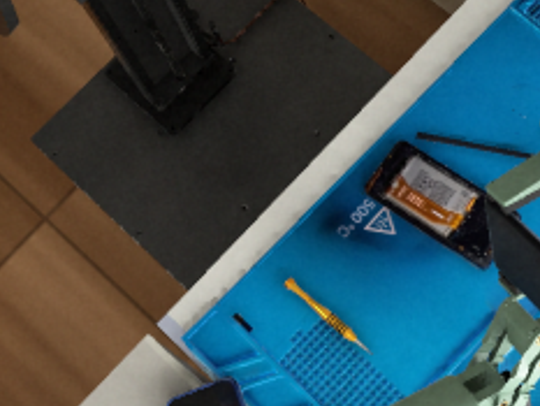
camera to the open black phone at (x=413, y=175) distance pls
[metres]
About 1.22m.
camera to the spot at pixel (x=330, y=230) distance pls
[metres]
About 1.22m.
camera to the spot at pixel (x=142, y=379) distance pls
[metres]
About 1.21m.
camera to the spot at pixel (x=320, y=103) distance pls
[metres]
About 2.01m.
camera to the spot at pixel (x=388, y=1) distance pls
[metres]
About 2.45m.
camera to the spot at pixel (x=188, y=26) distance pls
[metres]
About 1.88m.
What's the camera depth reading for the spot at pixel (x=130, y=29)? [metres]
About 1.82m.
